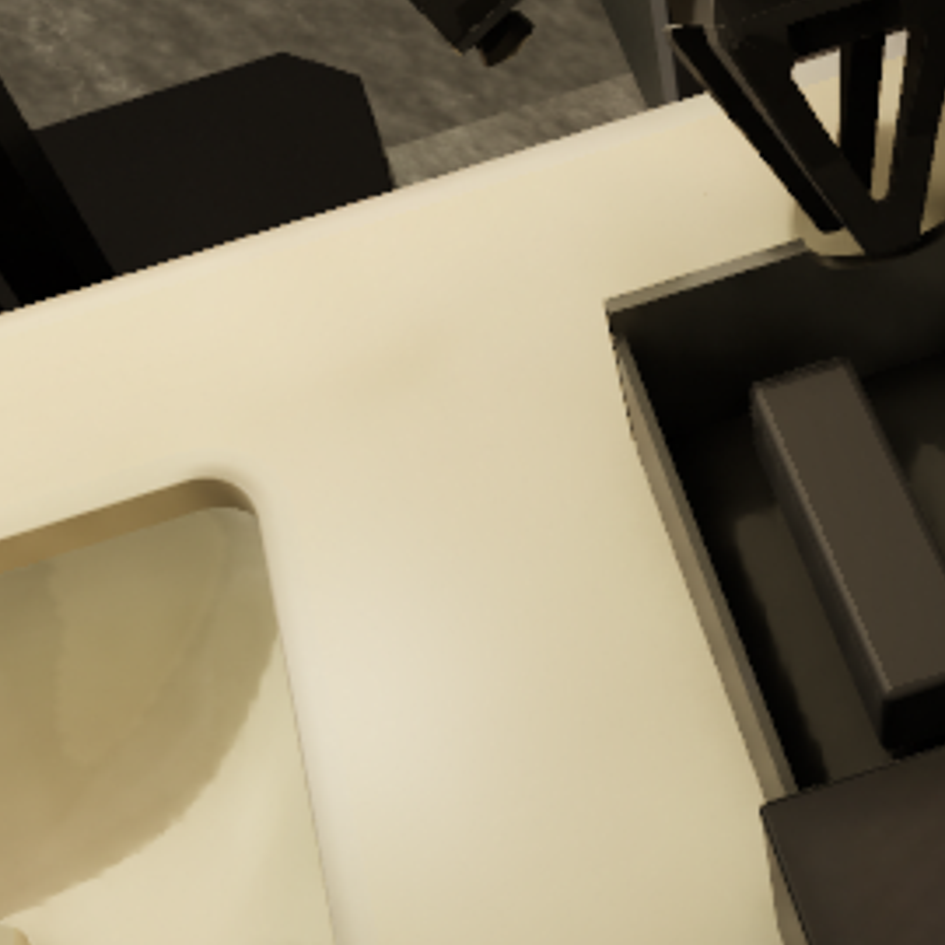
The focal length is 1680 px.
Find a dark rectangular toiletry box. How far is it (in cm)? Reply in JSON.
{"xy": [883, 582], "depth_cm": 43.1}
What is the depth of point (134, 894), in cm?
60.8
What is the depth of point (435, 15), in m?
0.450
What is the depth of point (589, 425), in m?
0.528
